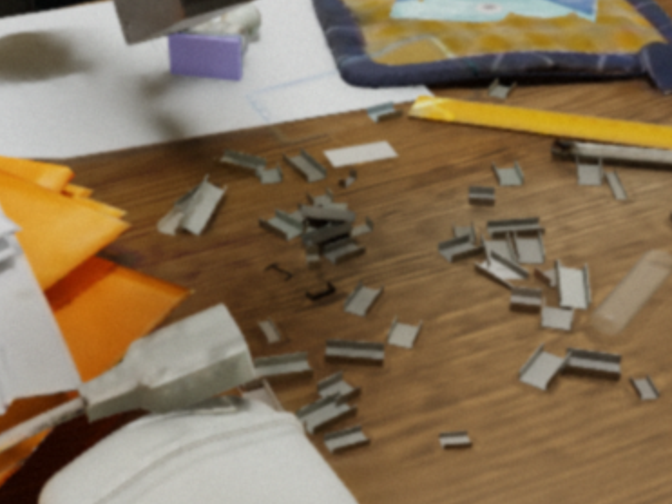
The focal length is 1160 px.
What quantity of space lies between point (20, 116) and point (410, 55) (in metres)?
0.235

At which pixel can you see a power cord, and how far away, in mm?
(180, 367), 390 mm

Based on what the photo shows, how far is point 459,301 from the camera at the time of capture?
1.744ft

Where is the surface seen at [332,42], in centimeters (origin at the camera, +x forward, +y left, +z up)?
(74.1, 0.3, 13.1)

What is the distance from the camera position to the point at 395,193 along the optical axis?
1.989ft

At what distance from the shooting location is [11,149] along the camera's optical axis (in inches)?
25.16

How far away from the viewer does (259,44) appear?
75.2 centimetres

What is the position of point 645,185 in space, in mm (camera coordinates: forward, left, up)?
(613, -149, 33)

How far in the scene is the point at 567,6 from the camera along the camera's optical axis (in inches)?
30.14

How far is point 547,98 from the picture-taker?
27.18 inches

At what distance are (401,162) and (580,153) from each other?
0.291 ft

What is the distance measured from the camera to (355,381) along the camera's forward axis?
485 millimetres

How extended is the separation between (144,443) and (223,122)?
0.314 m

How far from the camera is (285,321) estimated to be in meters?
0.517

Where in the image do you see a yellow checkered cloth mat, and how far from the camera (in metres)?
(627, 37), 0.729 metres
